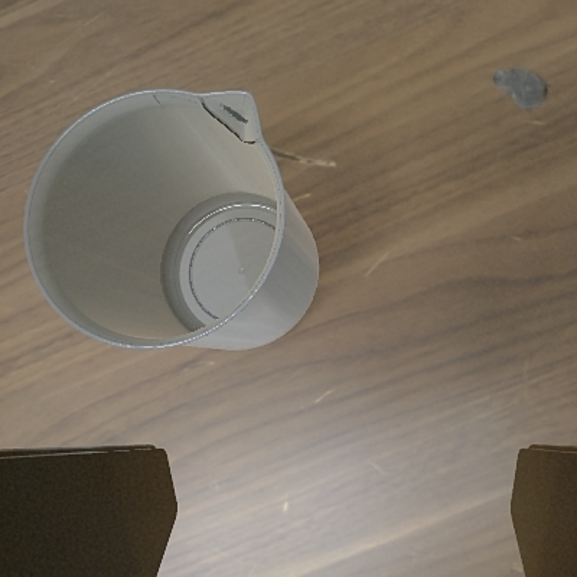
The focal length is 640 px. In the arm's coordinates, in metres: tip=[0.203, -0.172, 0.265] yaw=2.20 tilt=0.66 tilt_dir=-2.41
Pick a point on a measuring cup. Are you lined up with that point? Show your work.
Measuring cup: pixel (196, 232)
Spot straight below the gripper: (395, 412)
Gap right in the image ≈ -0.087 m
Gap up in the image ≈ 0.077 m
Image right, in the arm's axes = (cos(yaw), sin(yaw)) = (cos(2.20), sin(2.20)) = (-0.589, 0.808)
Image up, in the arm's axes = (-sin(yaw), cos(yaw)) = (-0.808, -0.589)
Move = gap right × image right + gap up × image up = -0.087 × (-0.589, 0.808) + 0.077 × (-0.808, -0.589) = (-0.011, -0.116) m
Target = tip + move = (0.203, -0.172) + (-0.011, -0.116) = (0.192, -0.288) m
Distance to move = √((-0.011)² + (-0.116)²) = 0.117 m
Lined up (within 0.02 m)? 0.117 ≥ 0.02, so no
